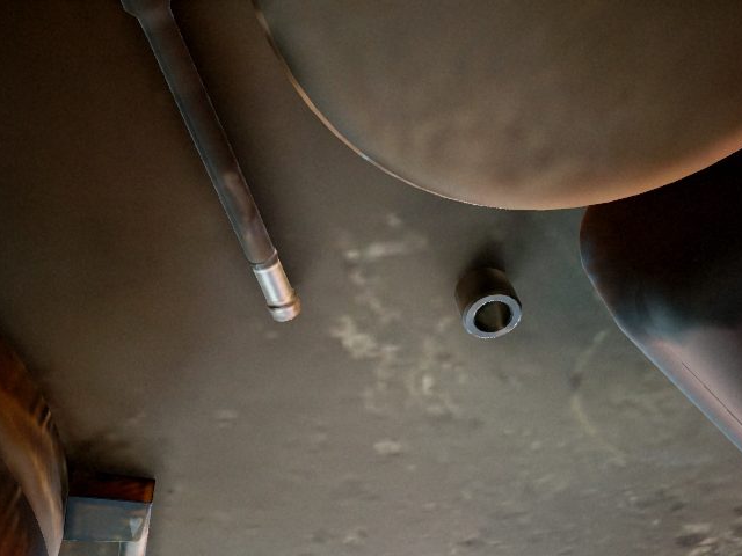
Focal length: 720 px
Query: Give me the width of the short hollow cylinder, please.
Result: 26 millimeters
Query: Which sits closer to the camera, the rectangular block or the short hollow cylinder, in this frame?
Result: the short hollow cylinder
